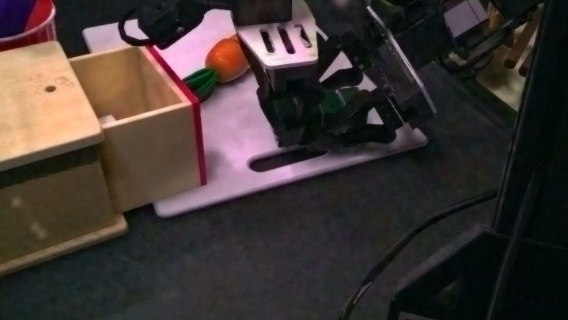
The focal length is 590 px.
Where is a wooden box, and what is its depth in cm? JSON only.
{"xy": [43, 185], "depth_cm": 44.2}
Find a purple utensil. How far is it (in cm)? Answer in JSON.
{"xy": [24, 0], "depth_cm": 49.6}
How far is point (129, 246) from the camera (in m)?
0.497
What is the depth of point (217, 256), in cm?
49.1
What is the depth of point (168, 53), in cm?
70.4
